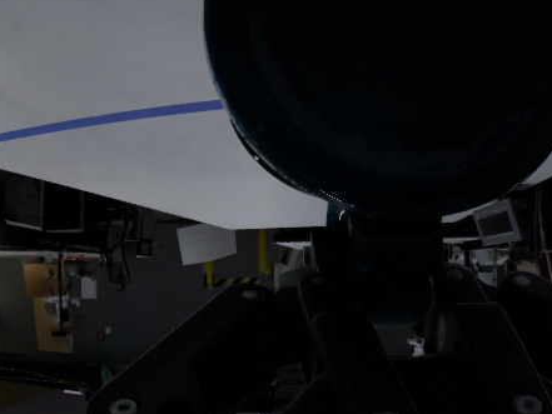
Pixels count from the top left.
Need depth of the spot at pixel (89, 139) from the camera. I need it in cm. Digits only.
45.9
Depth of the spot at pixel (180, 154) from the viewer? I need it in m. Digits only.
0.549
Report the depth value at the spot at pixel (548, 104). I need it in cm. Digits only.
10.4
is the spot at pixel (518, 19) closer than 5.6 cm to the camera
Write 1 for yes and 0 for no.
0
